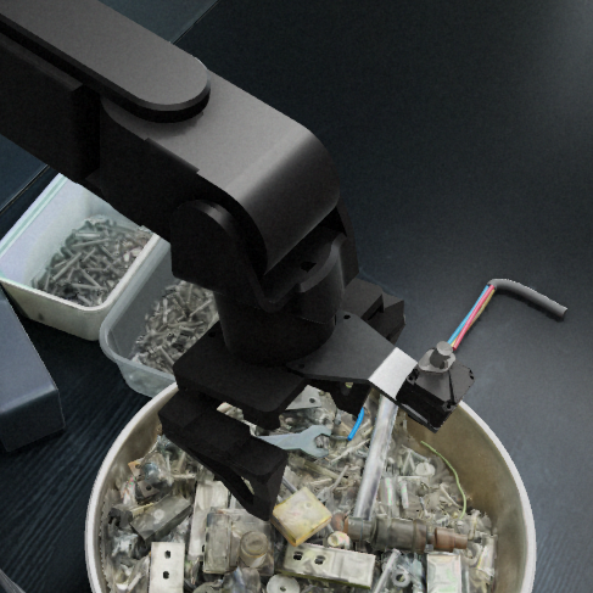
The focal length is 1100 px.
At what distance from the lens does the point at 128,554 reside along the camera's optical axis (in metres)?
0.685

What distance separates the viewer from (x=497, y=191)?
104.3 cm

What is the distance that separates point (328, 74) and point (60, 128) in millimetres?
679

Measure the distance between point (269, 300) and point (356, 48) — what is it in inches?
29.55

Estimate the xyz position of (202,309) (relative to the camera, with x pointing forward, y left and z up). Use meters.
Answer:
(0.885, 0.076, -0.011)

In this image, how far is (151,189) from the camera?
1.637 ft

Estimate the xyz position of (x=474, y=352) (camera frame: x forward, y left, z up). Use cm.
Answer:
(91.0, -14.6, -4.6)

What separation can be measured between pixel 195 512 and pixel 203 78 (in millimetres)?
311

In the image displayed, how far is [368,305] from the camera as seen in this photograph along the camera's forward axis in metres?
0.562

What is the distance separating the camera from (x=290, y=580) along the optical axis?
0.675 m

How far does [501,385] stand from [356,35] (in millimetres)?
489

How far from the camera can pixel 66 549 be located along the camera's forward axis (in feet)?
2.543

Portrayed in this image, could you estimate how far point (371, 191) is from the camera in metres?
1.038

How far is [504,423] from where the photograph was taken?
0.864 meters

